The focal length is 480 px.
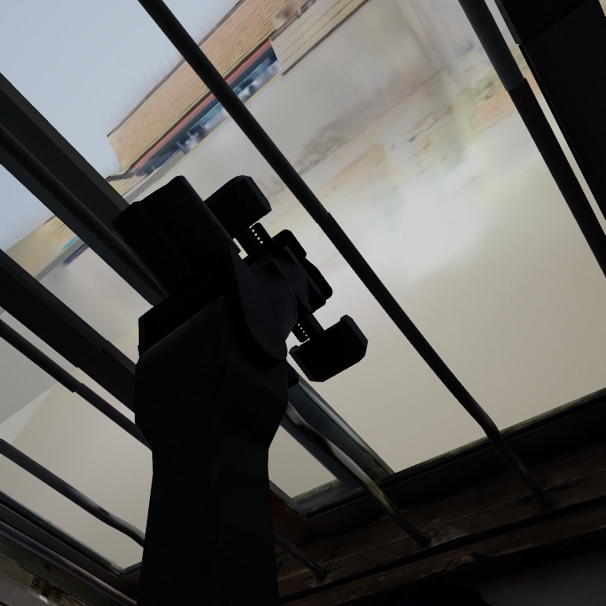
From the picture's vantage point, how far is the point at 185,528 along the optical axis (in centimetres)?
17.3

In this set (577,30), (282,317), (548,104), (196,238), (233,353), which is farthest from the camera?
(548,104)

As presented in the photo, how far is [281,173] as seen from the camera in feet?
1.191

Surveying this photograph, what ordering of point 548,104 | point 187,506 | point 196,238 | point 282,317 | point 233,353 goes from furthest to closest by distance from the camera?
point 548,104 → point 282,317 → point 196,238 → point 233,353 → point 187,506

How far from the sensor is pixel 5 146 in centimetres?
36.9

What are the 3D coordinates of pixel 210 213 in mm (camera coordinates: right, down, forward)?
(-59, -57, 307)

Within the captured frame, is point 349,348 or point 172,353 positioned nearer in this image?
point 172,353

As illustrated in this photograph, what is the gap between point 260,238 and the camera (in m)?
0.405

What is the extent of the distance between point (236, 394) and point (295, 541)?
25.06 inches

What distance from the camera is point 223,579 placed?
15.5 centimetres

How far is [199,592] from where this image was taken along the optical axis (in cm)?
15.2

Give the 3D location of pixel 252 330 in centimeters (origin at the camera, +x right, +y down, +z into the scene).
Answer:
(-2.5, 1.3, 23.6)

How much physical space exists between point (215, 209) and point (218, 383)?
0.215m

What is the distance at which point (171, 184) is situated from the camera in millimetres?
291

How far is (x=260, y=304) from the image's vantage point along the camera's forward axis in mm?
264

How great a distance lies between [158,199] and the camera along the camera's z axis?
0.933ft

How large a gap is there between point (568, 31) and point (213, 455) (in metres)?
0.392

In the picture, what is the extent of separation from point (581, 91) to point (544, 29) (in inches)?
2.27

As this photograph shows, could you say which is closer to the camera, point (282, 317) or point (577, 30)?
point (282, 317)

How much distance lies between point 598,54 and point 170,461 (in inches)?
16.30

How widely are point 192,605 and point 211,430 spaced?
0.208ft

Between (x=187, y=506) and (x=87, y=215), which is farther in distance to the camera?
(x=87, y=215)

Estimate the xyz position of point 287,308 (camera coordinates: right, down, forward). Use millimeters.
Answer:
(-10, 4, 328)
